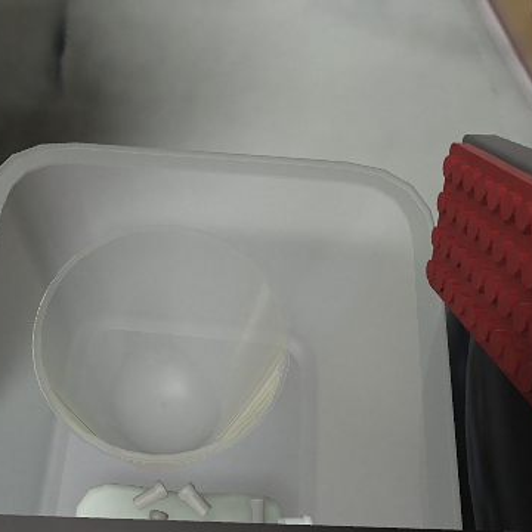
Which side of the fingers is the clear cup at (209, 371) on, and how far over? In centimeters, please. right by 0.8 centimetres
Where does the surface at (265, 6) sit, left or right, with respect to the gripper? right
As seen by the hand camera, should the hand move up or down to line up on the clear cup? down
Say whether the surface at (497, 118) is left of the gripper. no
Relative to the claw's center line in the wrist camera, how far up or down is the surface at (265, 6)? In centimeters, please. up by 2.4 centimetres
How far away along the pointing direction is the clear cup from the gripper fingertips? In centimeters, please. 10.5 centimetres
How far is it, along the gripper's heading, from the fingertips to the surface at (265, 6)? In centimeters, please. 24.5 centimetres
